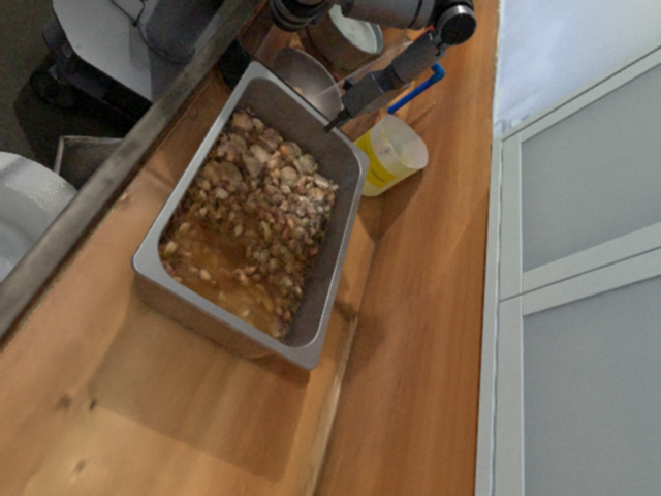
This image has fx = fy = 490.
closest between the large metal tray located at column 329, row 146 and point column 137, row 137	point column 137, row 137
estimated depth of the blue pipe located at column 406, row 98	1456 mm
point column 568, row 466 or point column 588, row 195 farther away	point column 588, row 195
